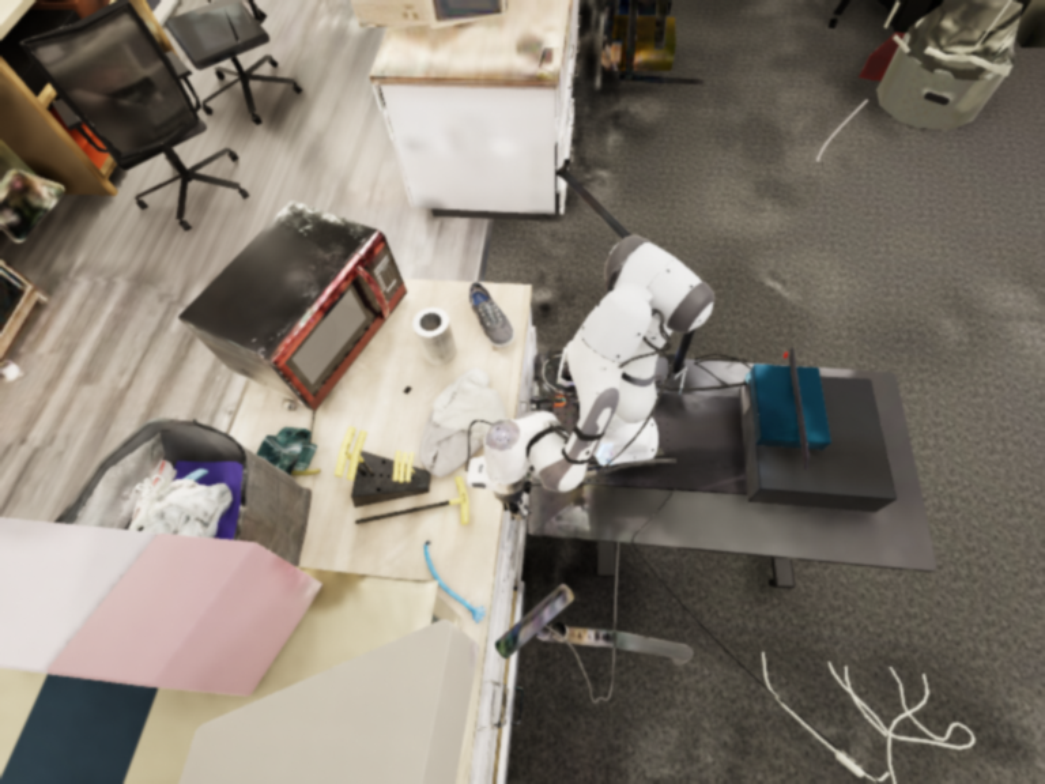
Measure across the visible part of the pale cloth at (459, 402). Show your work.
Physical size ≈ 18.4 cm
Opposite edges: (434, 411), (496, 390)
Size in pixels = sqrt((496 - 434)^2 + (411 - 390)^2) = 65 px
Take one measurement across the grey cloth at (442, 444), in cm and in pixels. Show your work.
Physical size ≈ 13.4 cm
Opposite edges: (427, 470), (453, 428)
Size in pixels = sqrt((453 - 427)^2 + (470 - 428)^2) = 49 px
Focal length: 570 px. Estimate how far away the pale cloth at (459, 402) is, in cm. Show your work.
Depth = focal length * physical size / size in pixels = 570 * 18.4 / 65 = 161.4 cm
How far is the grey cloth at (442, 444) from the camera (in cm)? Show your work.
Depth = focal length * physical size / size in pixels = 570 * 13.4 / 49 = 155.9 cm
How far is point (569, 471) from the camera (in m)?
1.115
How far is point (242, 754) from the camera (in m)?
0.705
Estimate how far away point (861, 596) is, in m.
2.130
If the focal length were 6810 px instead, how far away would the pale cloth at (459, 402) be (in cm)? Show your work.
Depth = focal length * physical size / size in pixels = 6810 * 18.4 / 65 = 1927.8 cm
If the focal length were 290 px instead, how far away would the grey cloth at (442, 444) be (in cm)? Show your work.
Depth = focal length * physical size / size in pixels = 290 * 13.4 / 49 = 79.3 cm
